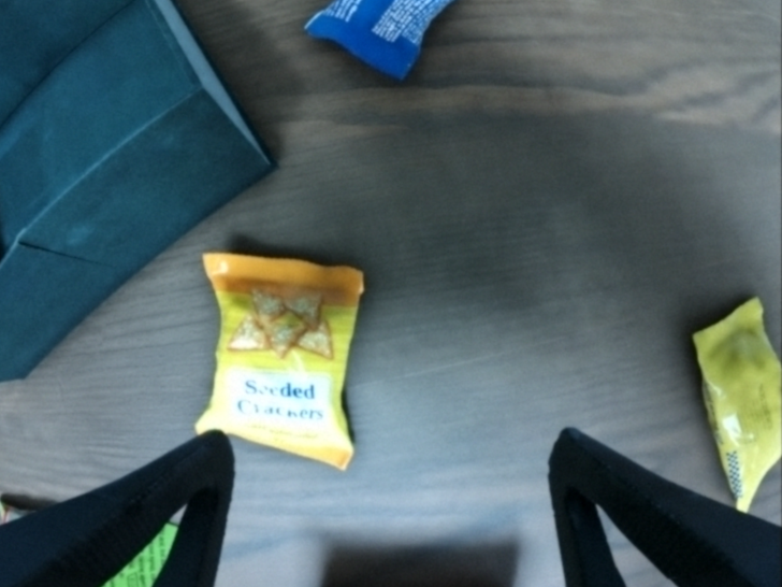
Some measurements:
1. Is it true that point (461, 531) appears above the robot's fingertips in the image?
no
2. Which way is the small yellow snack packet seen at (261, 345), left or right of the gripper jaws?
left
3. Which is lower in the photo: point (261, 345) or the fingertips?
the fingertips
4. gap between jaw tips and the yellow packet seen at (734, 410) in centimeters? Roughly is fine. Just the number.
19
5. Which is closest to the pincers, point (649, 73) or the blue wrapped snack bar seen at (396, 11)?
blue wrapped snack bar seen at (396, 11)
